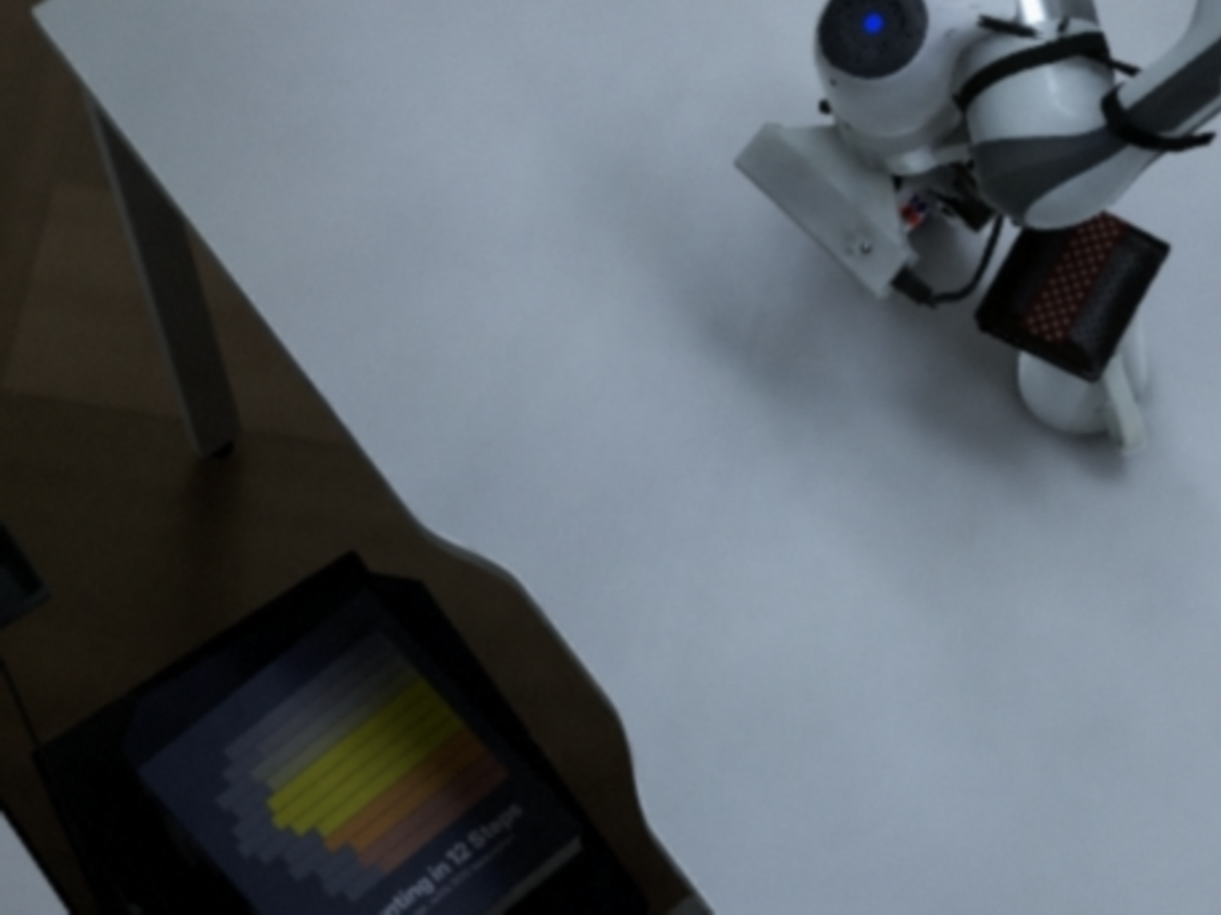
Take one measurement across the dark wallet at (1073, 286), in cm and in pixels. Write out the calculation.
Physical span ≈ 9.3 cm
Edges: (1008, 250), (1132, 319)
Span in pixels = √((1132 − 1008)² + (319 − 250)²) = 142 px
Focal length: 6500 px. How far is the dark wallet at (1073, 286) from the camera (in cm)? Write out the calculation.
Depth = focal length × physical span / span in pixels = 6500 × 9.3 / 142 = 425.7 cm
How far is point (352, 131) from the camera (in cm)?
438.3
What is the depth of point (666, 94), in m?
4.394
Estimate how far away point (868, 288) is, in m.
4.153
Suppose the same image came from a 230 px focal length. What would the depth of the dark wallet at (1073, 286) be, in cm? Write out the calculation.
Depth = focal length × physical span / span in pixels = 230 × 9.3 / 142 = 15.1 cm
